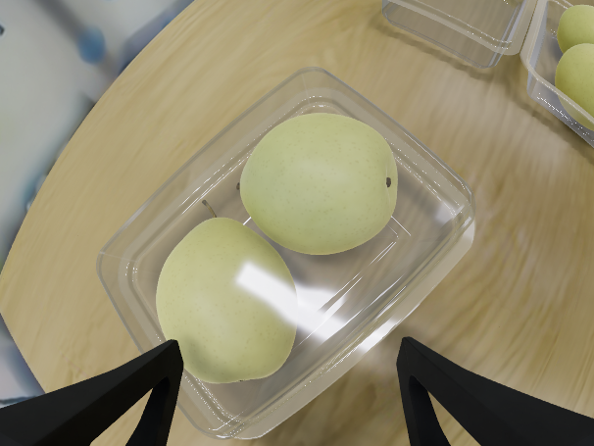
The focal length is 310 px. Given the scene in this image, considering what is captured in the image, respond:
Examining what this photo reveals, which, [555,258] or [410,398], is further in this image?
[555,258]

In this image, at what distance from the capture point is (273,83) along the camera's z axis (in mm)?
237

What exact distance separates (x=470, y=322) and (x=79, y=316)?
0.978ft

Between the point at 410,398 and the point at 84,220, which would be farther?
the point at 84,220

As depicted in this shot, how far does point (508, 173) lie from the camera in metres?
0.19

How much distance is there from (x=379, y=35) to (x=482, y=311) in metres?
0.24

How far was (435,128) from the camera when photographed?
8.07 inches

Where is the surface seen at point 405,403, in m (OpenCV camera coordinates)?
(0.038, 0.063, 0.091)

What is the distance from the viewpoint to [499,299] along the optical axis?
16.7cm

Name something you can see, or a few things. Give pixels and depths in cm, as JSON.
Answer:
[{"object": "clear plastic tray", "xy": [310, 248], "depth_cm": 11.3}]

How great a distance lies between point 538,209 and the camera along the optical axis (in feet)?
0.58

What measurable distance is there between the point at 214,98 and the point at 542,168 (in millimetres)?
275

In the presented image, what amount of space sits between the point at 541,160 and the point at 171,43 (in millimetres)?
372

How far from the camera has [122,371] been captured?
70 mm

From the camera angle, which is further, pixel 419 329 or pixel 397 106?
pixel 397 106

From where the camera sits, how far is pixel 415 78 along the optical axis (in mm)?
219

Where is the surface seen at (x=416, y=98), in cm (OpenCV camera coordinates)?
(9.2, -9.7, 21.4)

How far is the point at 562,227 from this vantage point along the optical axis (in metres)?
0.17
